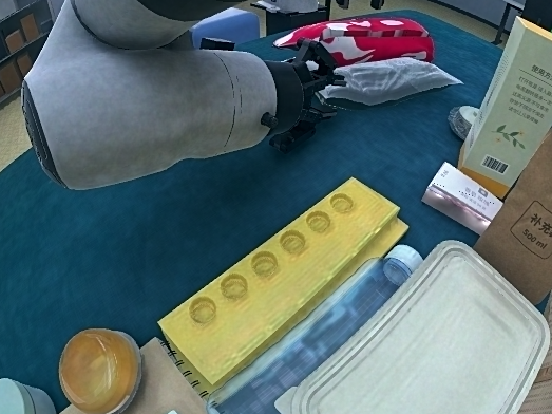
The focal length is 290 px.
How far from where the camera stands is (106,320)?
9.14 inches

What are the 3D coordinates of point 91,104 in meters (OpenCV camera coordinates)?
(-0.096, -0.051, 0.124)

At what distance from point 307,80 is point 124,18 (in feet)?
0.682

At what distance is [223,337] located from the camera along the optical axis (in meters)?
0.202

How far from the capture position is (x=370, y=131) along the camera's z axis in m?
0.378

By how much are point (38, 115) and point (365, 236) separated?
255mm

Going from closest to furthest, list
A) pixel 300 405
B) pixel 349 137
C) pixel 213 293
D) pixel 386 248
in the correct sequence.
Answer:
pixel 300 405 < pixel 213 293 < pixel 386 248 < pixel 349 137

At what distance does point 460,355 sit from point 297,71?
0.280m

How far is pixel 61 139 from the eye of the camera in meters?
0.118

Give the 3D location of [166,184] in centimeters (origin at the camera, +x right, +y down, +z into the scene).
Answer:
(-13.0, -2.6, 33.2)

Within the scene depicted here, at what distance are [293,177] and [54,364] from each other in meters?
0.327

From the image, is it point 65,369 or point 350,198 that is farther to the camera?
point 350,198

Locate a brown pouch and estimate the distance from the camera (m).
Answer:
(539,232), 0.167 m

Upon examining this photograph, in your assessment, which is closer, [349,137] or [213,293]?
[213,293]

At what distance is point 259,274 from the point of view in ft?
0.780

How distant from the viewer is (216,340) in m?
0.201

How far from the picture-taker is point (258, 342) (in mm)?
199

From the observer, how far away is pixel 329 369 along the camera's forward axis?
0.508 ft
